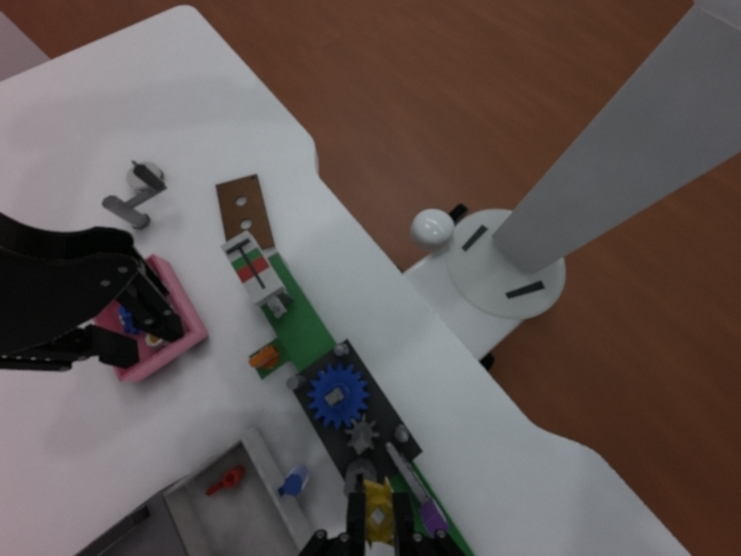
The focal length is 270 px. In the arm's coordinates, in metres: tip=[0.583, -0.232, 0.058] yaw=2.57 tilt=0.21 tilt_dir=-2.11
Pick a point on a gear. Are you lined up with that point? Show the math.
Gear: at (348, 389)
Spot straight below the gripper: (376, 466)
Gap right in the image ~ -0.022 m
Gap up in the image ~ 0.054 m
Image right, in the arm's axes = (cos(yaw), sin(yaw)) = (cos(2.57), sin(2.57)) = (-0.841, 0.541)
Image up, in the arm's axes = (-sin(yaw), cos(yaw)) = (-0.541, -0.841)
Move = gap right * image right + gap up * image up = -0.022 * (-0.841, 0.541) + 0.054 * (-0.541, -0.841) = (-0.011, -0.057) m
Goal = tip + move = (0.583, -0.232) + (-0.011, -0.057) = (0.572, -0.289) m
Distance to move = sqrt((-0.011)**2 + (-0.057)**2) = 0.058 m
Lined up (within 0.02 m)? 0.058 >= 0.02, so no
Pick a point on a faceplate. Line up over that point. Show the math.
Faceplate: at (265, 235)
Spot straight below the gripper: (376, 466)
Gap right in the image ~ -0.125 m
Gap up in the image ~ 0.215 m
Image right, in the arm's axes = (cos(yaw), sin(yaw)) = (cos(2.57), sin(2.57)) = (-0.841, 0.541)
Image up, in the arm's axes = (-sin(yaw), cos(yaw)) = (-0.541, -0.841)
Move = gap right * image right + gap up * image up = -0.125 * (-0.841, 0.541) + 0.215 * (-0.541, -0.841) = (-0.011, -0.248) m
Goal = tip + move = (0.583, -0.232) + (-0.011, -0.248) = (0.572, -0.480) m
Distance to move = sqrt((-0.011)**2 + (-0.248)**2) = 0.248 m
Lined up already (within 0.02 m)? 0.248 >= 0.02, so no
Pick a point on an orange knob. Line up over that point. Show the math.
Orange knob: at (266, 356)
Spot straight below the gripper: (376, 466)
Gap right in the image ~ -0.089 m
Gap up in the image ~ 0.079 m
Image right, in the arm's axes = (cos(yaw), sin(yaw)) = (cos(2.57), sin(2.57)) = (-0.841, 0.541)
Image up, in the arm's axes = (-sin(yaw), cos(yaw)) = (-0.541, -0.841)
Move = gap right * image right + gap up * image up = -0.089 * (-0.841, 0.541) + 0.079 * (-0.541, -0.841) = (0.032, -0.115) m
Goal = tip + move = (0.583, -0.232) + (0.032, -0.115) = (0.615, -0.347) m
Distance to move = sqrt(0.032**2 + (-0.115)**2) = 0.119 m
Lined up already (within 0.02 m)? 0.119 >= 0.02, so no
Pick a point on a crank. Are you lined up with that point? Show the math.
Crank: at (119, 206)
Spot straight below the gripper: (376, 466)
Gap right in the image ~ -0.267 m
Gap up in the image ~ 0.231 m
Image right, in the arm's axes = (cos(yaw), sin(yaw)) = (cos(2.57), sin(2.57)) = (-0.841, 0.541)
Image up, in the arm's axes = (-sin(yaw), cos(yaw)) = (-0.541, -0.841)
Move = gap right * image right + gap up * image up = -0.267 * (-0.841, 0.541) + 0.231 * (-0.541, -0.841) = (0.100, -0.339) m
Goal = tip + move = (0.583, -0.232) + (0.100, -0.339) = (0.683, -0.571) m
Distance to move = sqrt(0.100**2 + (-0.339)**2) = 0.353 m
Lined up (within 0.02 m)? 0.353 >= 0.02, so no
